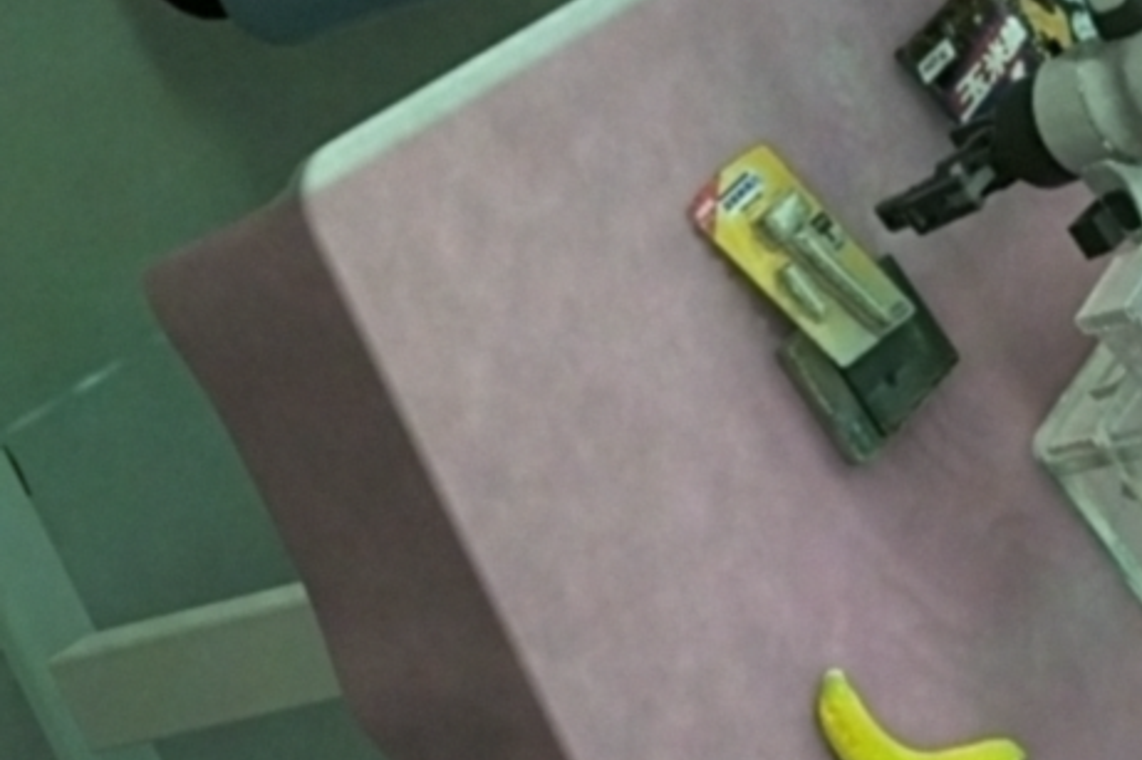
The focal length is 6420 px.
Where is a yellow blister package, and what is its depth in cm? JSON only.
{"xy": [791, 221], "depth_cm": 437.8}
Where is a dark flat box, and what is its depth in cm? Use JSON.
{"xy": [865, 419], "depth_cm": 441.7}
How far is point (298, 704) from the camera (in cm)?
462.6
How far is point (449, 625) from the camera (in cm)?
420.8
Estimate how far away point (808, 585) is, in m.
4.38
